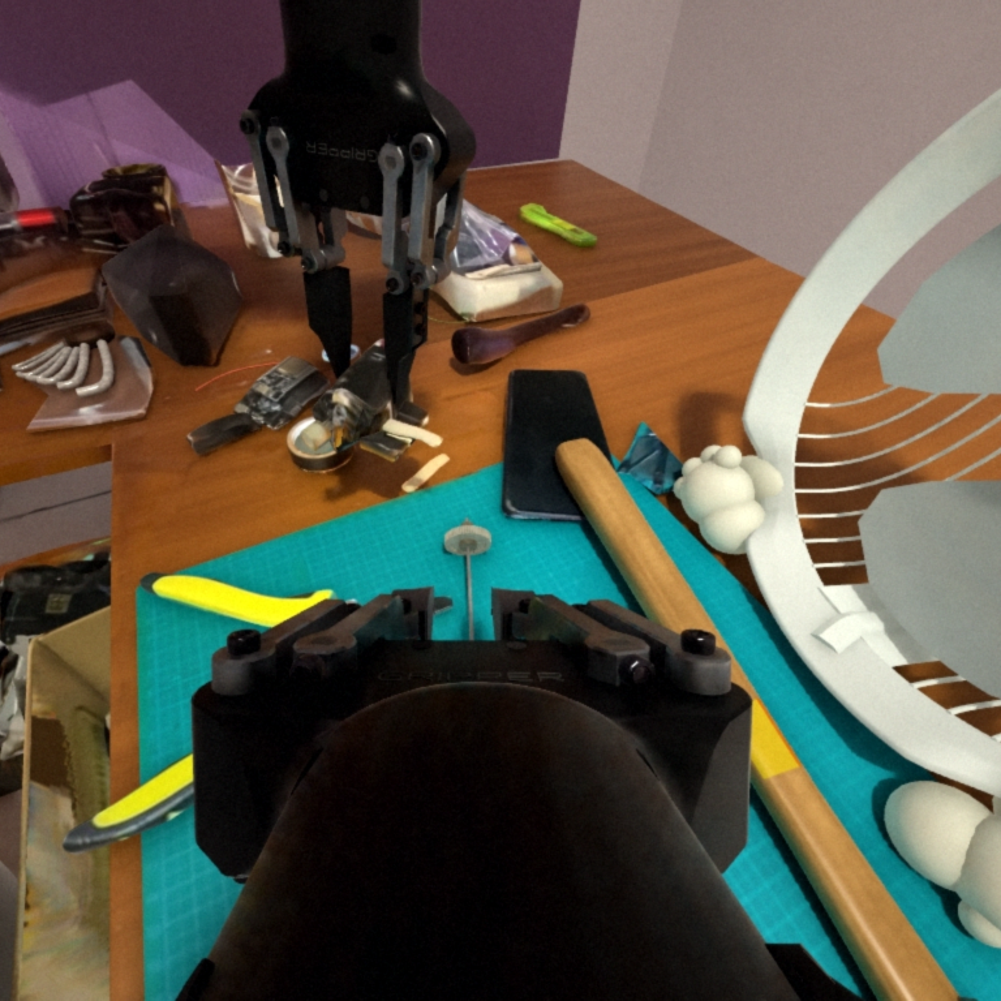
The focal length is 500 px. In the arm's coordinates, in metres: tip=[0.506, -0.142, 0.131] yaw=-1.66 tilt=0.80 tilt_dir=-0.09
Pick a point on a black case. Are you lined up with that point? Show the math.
Black case: at (179, 275)
Going straight down, the gripper lands at: (460, 659)
Error right in the image ≈ -0.224 m
Error up in the image ≈ 0.297 m
Image right, in the arm's axes = (cos(yaw), sin(yaw)) = (cos(-1.66), sin(-1.66)) = (-0.089, -0.996)
Image up, in the arm's axes = (-sin(yaw), cos(yaw)) = (0.996, -0.089)
Move = error right × image right + error up × image up = -0.224 × (-0.089, -0.996) + 0.297 × (0.996, -0.089) = (0.316, 0.197) m
Goal = tip + move = (0.506, -0.142) + (0.316, 0.197) = (0.822, 0.055) m
Length of the move = √(0.316² + 0.197²) = 0.372 m
Lined up (within 0.02 m)? 0.372 ≥ 0.02, so no
